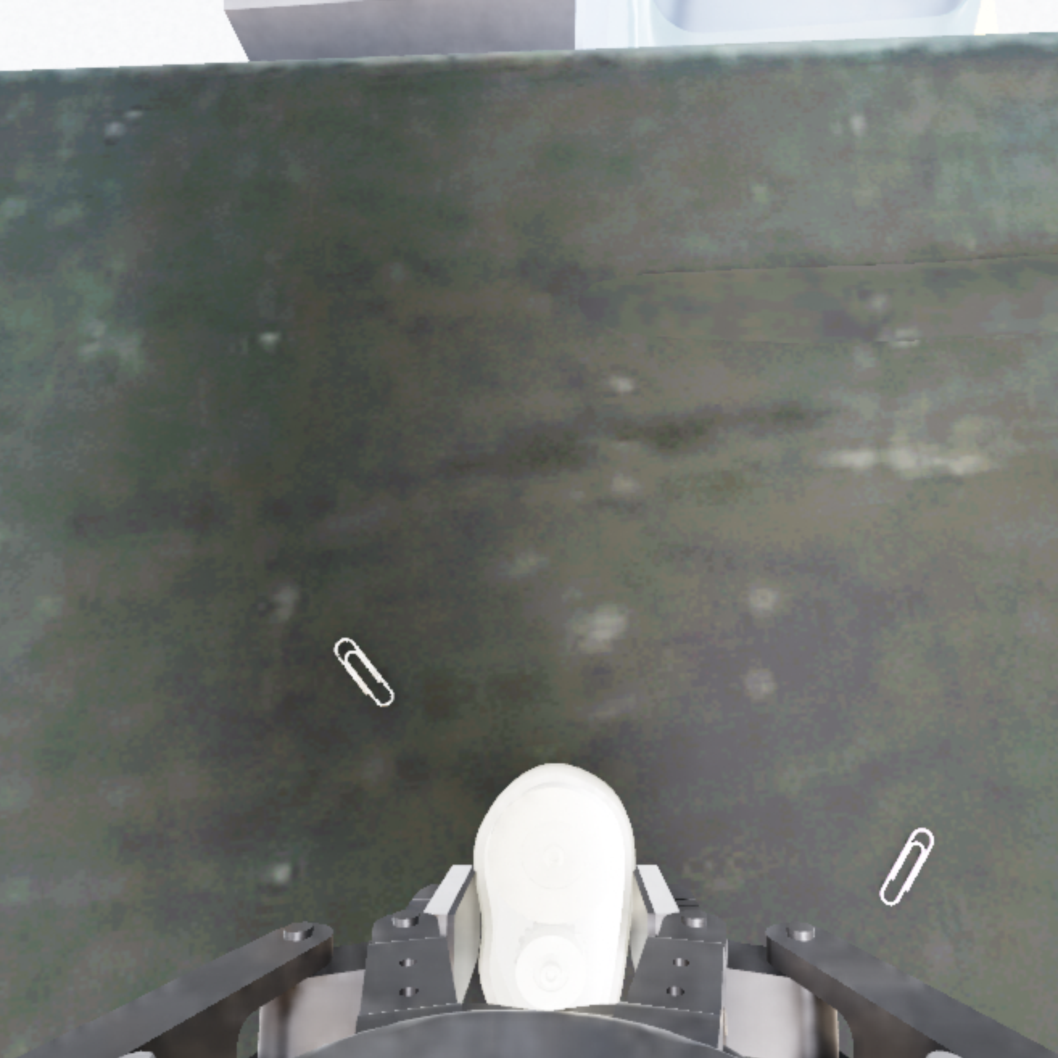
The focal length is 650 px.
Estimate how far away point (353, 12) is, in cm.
26.2
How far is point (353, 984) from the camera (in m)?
0.114
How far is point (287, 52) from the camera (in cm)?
27.5
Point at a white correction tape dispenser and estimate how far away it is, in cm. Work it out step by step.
Pixel: (566, 907)
Endpoints: (477, 886), (632, 886)
Size in the image = 632 − 477 = 155 px
True size ≈ 3.8 cm
Distance from the camera = focal length × true size / size in the image = 650 × 3.8 / 155 = 15.9 cm
